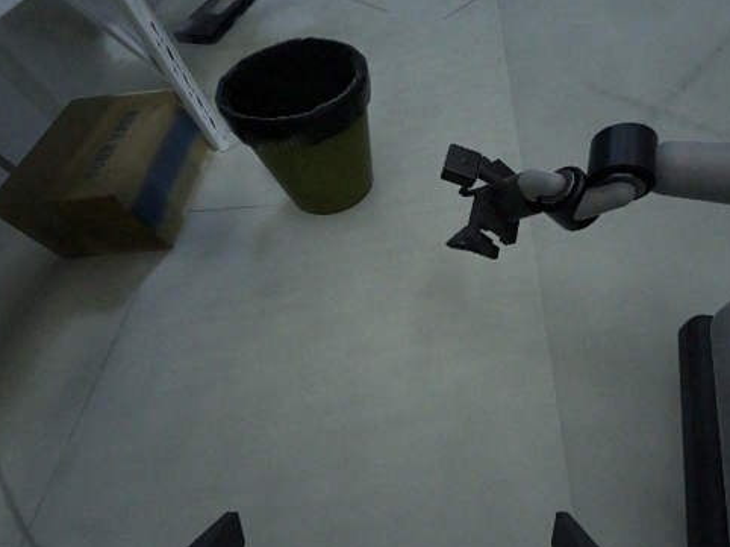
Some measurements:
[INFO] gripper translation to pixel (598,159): 18 centimetres to the right, 8 centimetres up, 32 centimetres forward
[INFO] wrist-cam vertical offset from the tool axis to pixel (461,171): 6 centimetres up
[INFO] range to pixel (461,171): 45 centimetres
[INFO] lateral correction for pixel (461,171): Right
